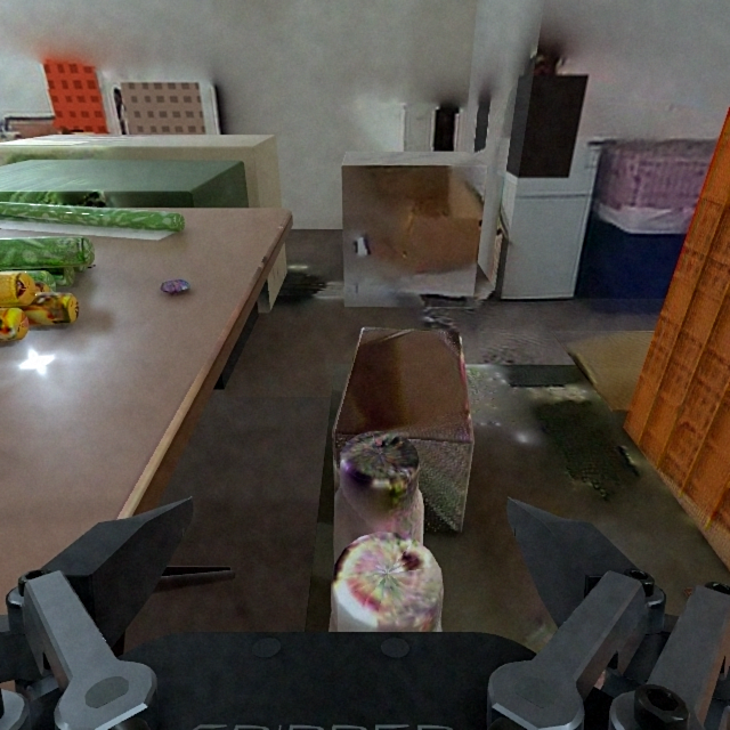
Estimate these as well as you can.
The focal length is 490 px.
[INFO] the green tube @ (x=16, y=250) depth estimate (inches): 18.5
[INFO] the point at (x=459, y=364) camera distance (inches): 23.3
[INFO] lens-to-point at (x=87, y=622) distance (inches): 2.8
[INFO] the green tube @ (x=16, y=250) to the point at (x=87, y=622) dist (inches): 20.3
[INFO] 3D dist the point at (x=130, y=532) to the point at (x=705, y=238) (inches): 24.9
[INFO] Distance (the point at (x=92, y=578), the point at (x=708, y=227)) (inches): 25.5
